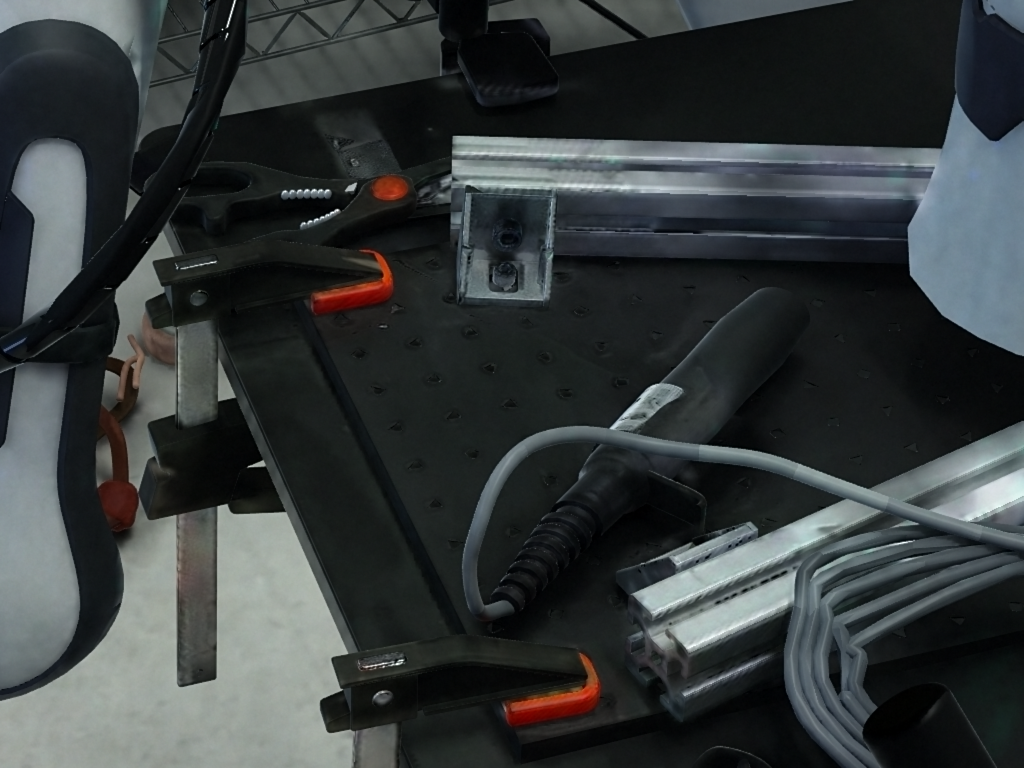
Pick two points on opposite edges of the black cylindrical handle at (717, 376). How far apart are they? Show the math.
True size ≈ 3.1 cm
Opposite edges: (692, 350), (743, 402)
Apparent size = √((743 - 692)² + (402 - 350)²) = 73 px
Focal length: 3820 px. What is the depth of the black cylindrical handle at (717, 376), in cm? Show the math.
Distance = focal length × true size / apparent size = 3820 × 3.1 / 73 = 162.2 cm
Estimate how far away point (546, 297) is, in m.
1.664
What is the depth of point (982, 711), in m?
1.496
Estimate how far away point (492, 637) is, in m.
1.464
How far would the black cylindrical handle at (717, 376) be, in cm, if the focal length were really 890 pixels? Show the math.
Distance = focal length × true size / apparent size = 890 × 3.1 / 73 = 37.8 cm
